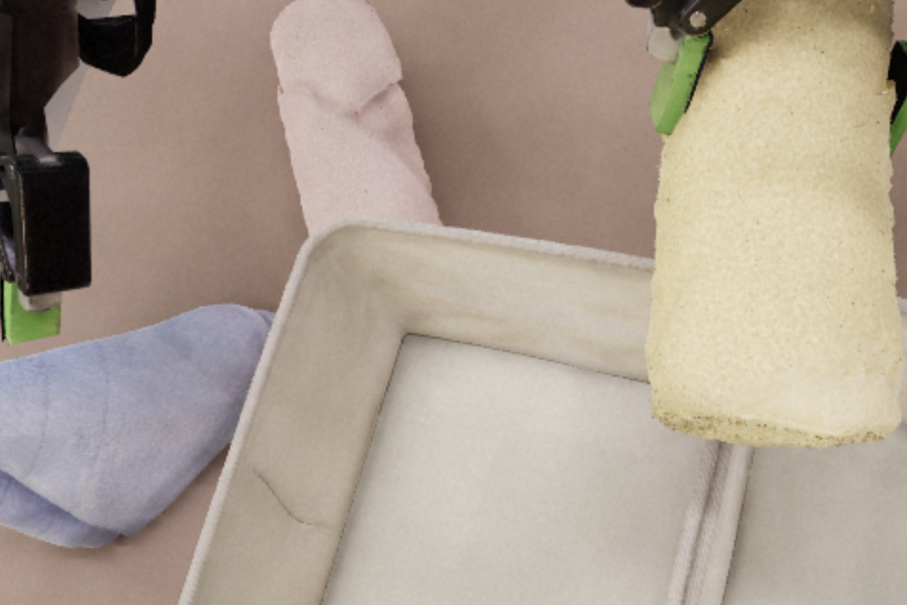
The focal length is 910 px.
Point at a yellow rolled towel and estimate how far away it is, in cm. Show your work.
Pixel: (778, 88)
Edge pixels: (654, 204), (889, 198)
Apparent size = √((889 - 654)² + (204 - 198)²) = 235 px
Physical size ≈ 7.6 cm
Depth = focal length × physical size / apparent size = 910 × 7.6 / 235 = 29.4 cm
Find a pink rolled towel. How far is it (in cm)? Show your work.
Pixel: (335, 48)
Edge pixels: (285, 133), (406, 101)
Apparent size = √((406 - 285)² + (133 - 101)²) = 125 px
Physical size ≈ 8.3 cm
Depth = focal length × physical size / apparent size = 910 × 8.3 / 125 = 60.4 cm
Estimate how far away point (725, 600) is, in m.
0.500
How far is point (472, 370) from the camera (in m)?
0.572
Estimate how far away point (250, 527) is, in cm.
47.2
